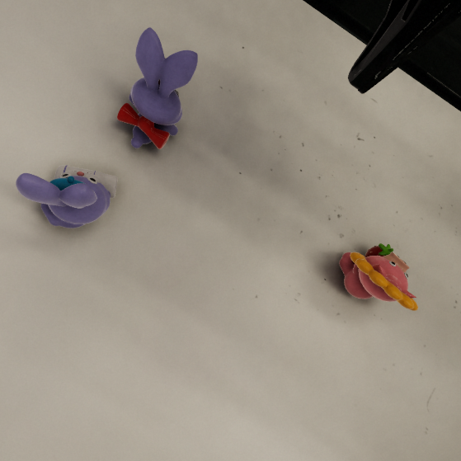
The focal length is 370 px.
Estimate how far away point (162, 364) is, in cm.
25.5
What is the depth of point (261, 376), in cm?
27.2
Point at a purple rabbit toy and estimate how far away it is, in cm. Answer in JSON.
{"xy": [82, 204], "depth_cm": 20.2}
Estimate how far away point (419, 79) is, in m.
0.41
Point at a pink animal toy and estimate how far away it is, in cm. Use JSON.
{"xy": [379, 279], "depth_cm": 25.2}
